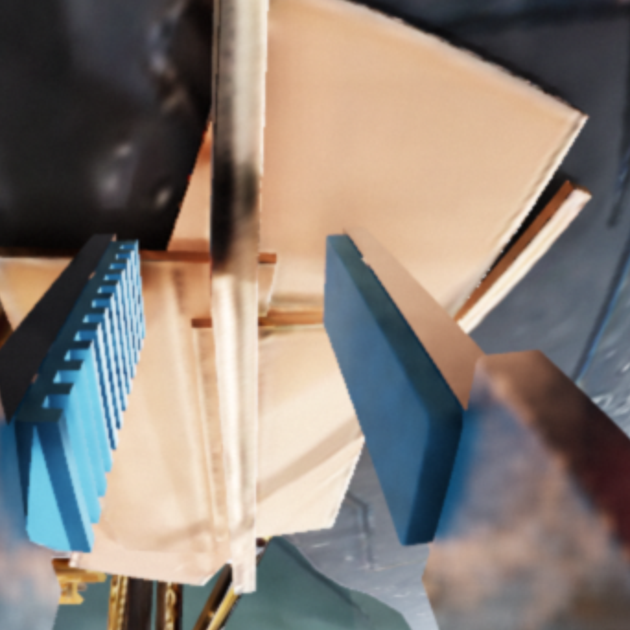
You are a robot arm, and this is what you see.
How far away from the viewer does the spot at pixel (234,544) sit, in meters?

about 0.176 m

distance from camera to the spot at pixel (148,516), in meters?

about 0.168 m

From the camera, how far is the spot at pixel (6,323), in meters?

about 0.238 m

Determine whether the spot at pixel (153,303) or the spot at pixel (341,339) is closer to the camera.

the spot at pixel (341,339)

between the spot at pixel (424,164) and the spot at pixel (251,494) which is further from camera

the spot at pixel (251,494)

